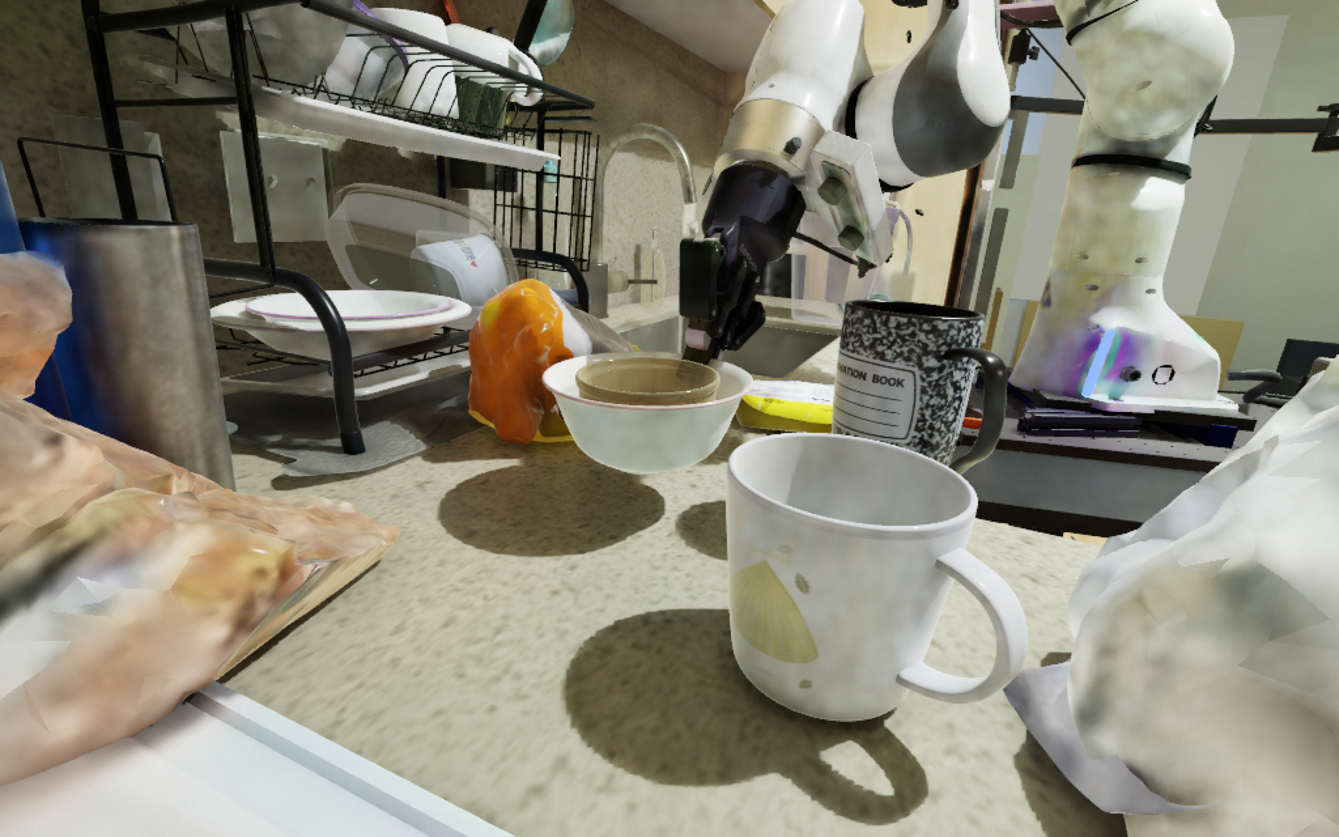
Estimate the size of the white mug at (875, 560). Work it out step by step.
Physical span ≈ 12.9 cm
Edge pixels: (872, 440), (881, 715)
Span in pixels = sqrt((881 - 872)^2 + (715 - 440)^2) = 275 px
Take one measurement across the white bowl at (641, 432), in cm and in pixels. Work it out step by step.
Physical span ≈ 11.4 cm
Edge pixels: (562, 413), (734, 413)
Span in pixels = 734 - 562 = 172 px
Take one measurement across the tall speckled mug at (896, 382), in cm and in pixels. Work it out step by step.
Physical span ≈ 10.5 cm
Edge pixels: (835, 374), (1006, 398)
Span in pixels = sqrt((1006 - 835)^2 + (398 - 374)^2) = 173 px
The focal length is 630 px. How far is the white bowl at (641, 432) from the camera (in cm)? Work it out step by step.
Depth = focal length * physical span / span in pixels = 630 * 11.4 / 172 = 41.8 cm
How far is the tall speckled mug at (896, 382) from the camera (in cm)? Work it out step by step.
Depth = focal length * physical span / span in pixels = 630 * 10.5 / 173 = 38.2 cm
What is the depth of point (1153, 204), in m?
0.655
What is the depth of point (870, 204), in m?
0.473
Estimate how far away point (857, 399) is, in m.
0.408
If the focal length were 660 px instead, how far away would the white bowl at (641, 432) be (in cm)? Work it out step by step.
Depth = focal length * physical span / span in pixels = 660 * 11.4 / 172 = 43.7 cm
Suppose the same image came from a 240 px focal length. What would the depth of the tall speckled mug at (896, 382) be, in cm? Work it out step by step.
Depth = focal length * physical span / span in pixels = 240 * 10.5 / 173 = 14.6 cm
